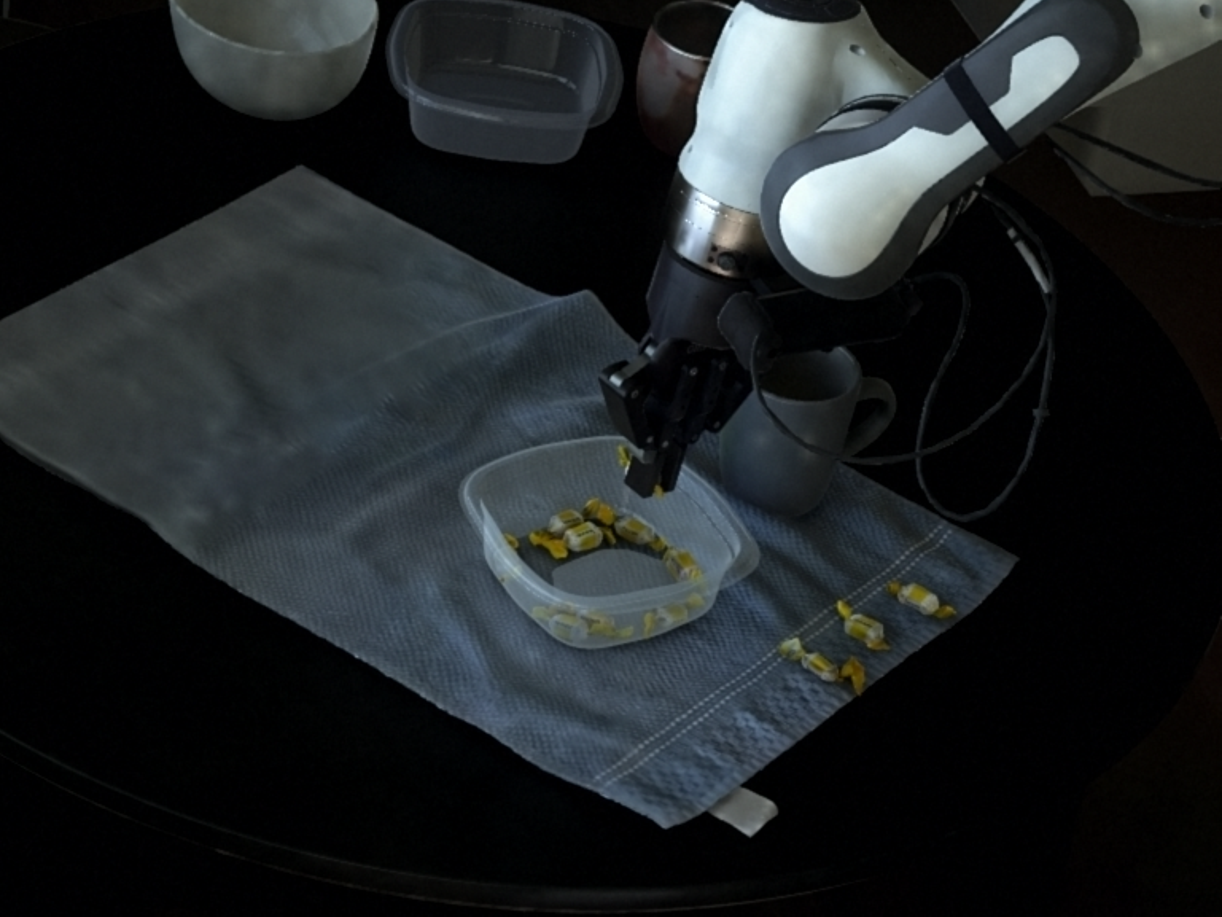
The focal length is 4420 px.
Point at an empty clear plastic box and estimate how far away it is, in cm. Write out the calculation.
Position in the image: (463, 45)
Edge pixels: (386, 60), (618, 99)
Span in pixels = sqrt((618 - 386)**2 + (99 - 60)**2) = 235 px
Physical span ~ 17.6 cm
Depth = focal length * physical span / span in pixels = 4420 * 17.6 / 235 = 331.0 cm
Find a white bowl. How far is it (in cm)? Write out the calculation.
Position in the image: (231, 39)
Edge pixels: (170, 12), (370, 52)
Span in pixels = sqrt((370 - 170)**2 + (52 - 12)**2) = 204 px
Physical span ~ 15.2 cm
Depth = focal length * physical span / span in pixels = 4420 * 15.2 / 204 = 329.3 cm
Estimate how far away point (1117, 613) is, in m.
2.95
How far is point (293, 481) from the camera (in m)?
2.95
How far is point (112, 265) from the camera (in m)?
3.14
